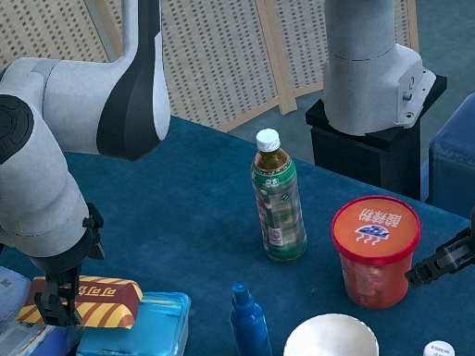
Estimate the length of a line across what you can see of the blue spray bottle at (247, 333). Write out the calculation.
Actual span ~ 4.1 cm
Edge pixels: (234, 336), (266, 329)
Span in pixels = sqrt((266 - 234)**2 + (336 - 329)**2) = 33 px
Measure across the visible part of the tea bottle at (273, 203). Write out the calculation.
Actual span ~ 6.0 cm
Edge pixels: (257, 206), (299, 200)
Span in pixels = sqrt((299 - 257)**2 + (206 - 200)**2) = 42 px
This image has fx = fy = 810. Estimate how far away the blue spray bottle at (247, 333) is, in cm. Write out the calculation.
Distance from the camera = focal length * actual span / span in pixels = 810 * 4.1 / 33 = 100.6 cm
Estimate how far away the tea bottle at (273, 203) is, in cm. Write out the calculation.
Distance from the camera = focal length * actual span / span in pixels = 810 * 6.0 / 42 = 115.7 cm
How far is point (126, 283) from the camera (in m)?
1.065
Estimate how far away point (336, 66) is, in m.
1.310
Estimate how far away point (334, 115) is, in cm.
137.3
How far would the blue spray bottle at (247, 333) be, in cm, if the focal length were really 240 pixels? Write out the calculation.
Distance from the camera = focal length * actual span / span in pixels = 240 * 4.1 / 33 = 29.8 cm
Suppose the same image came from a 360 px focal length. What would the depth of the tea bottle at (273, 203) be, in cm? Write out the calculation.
Distance from the camera = focal length * actual span / span in pixels = 360 * 6.0 / 42 = 51.4 cm
